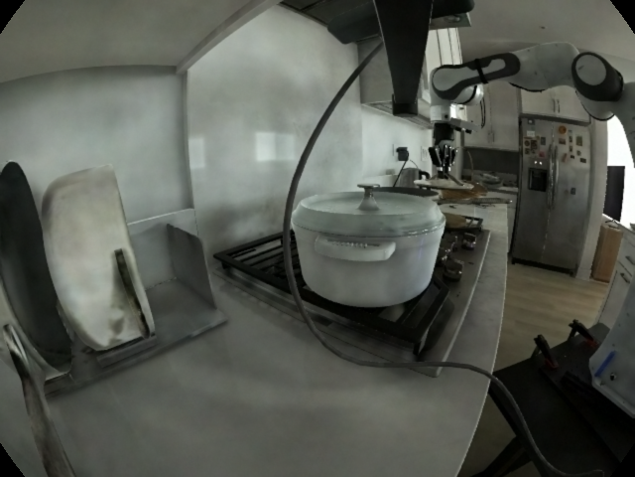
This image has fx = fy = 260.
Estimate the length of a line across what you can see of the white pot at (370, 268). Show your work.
Actual size ≈ 19.2 cm
Edge pixels: (300, 263), (434, 265)
Size in pixels = √((434 - 300)² + (265 - 263)²) = 134 px
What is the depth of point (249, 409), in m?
0.233
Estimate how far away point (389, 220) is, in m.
0.294
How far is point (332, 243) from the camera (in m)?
0.283
